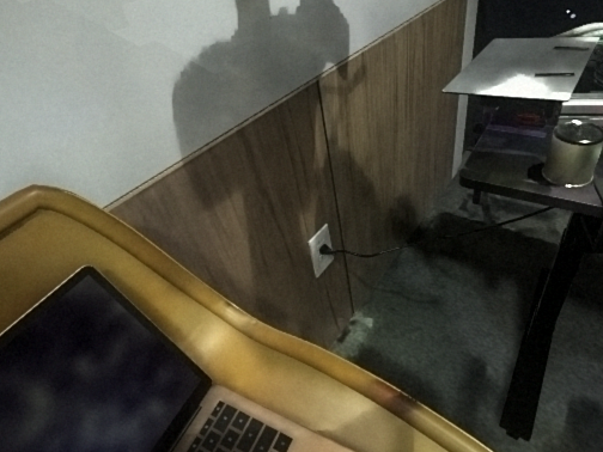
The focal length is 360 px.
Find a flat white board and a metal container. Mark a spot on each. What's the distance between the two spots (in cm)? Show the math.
Flat white board: at (530, 79), depth ≈ 63.2 cm
Metal container: at (571, 152), depth ≈ 45.8 cm
Offset across the image ≈ 15.7 cm
Depth offset = 63.2 - 45.8 = 17.4 cm
Straight-line distance = √(offset across the image² + depth offset²) = √(15.7² + 17.4²) = 23.4 cm
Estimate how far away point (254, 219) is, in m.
0.754
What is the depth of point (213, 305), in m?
0.474
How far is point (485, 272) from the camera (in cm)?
139.5
